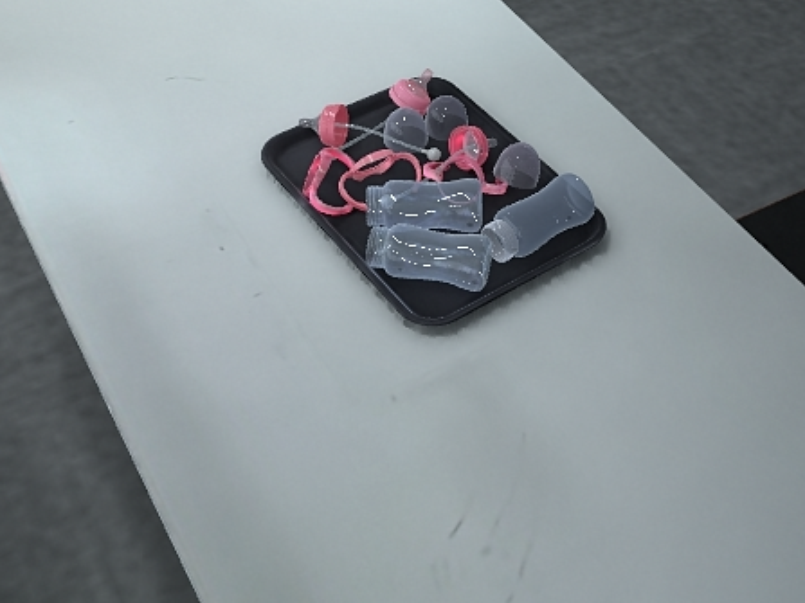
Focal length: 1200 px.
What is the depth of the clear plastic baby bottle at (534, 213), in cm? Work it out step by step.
True span ≈ 5.9 cm
Edges: (526, 198), (549, 239)
Span in pixels = sqrt((549 - 526)^2 + (239 - 198)^2) = 47 px
Depth = focal length * true span / span in pixels = 1200 * 5.9 / 47 = 150.6 cm
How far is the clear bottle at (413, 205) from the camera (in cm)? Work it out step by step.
True span ≈ 14.5 cm
Edges: (366, 205), (482, 205)
Span in pixels = 482 - 366 = 116 px
Depth = focal length * true span / span in pixels = 1200 * 14.5 / 116 = 150.0 cm
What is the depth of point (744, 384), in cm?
138.7
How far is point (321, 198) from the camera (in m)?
1.57
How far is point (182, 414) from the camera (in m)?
1.32
